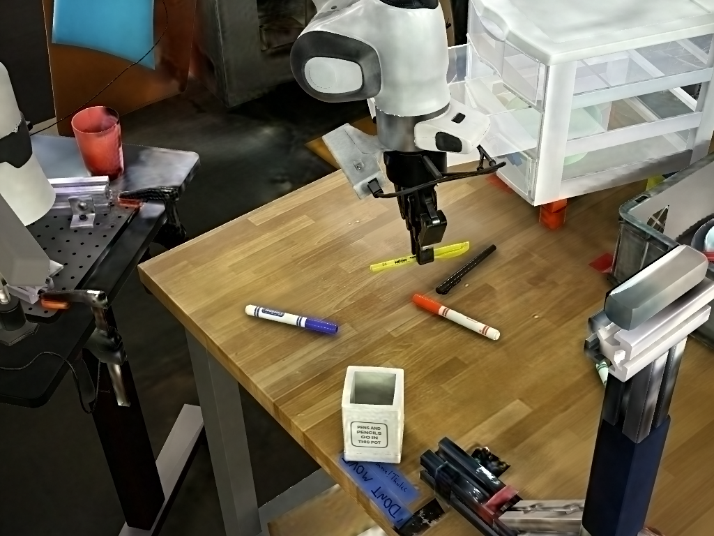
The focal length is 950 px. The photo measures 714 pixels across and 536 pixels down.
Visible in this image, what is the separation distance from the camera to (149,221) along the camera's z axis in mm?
1527

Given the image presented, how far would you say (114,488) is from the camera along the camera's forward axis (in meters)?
2.057

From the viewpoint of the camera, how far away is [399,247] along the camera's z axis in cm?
146.0

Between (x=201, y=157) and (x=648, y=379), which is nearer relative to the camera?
(x=648, y=379)

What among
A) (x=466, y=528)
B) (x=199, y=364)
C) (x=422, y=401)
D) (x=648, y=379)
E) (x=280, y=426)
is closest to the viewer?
(x=648, y=379)

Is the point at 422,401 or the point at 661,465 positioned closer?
the point at 661,465

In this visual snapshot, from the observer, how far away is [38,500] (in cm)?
204.0

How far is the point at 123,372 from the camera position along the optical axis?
65.12 inches

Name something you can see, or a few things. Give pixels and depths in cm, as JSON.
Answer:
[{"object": "white pen holder", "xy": [364, 398], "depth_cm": 116.2}, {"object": "red cup", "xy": [98, 149], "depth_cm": 156.7}, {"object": "red block", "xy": [553, 213], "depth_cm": 146.1}]

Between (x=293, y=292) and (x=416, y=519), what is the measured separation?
1.400ft

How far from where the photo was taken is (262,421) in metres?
2.190

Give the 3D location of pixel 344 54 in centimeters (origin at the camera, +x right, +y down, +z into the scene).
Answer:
(-1.3, -23.6, 104.4)

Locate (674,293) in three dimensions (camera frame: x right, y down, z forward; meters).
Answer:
(0.230, 0.018, 0.686)

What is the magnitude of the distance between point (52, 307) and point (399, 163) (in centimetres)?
56.2

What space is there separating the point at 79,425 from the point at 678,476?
149.5cm

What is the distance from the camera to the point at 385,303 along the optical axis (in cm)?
136.3

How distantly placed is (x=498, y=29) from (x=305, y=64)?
424 millimetres

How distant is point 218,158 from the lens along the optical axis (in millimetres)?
3045
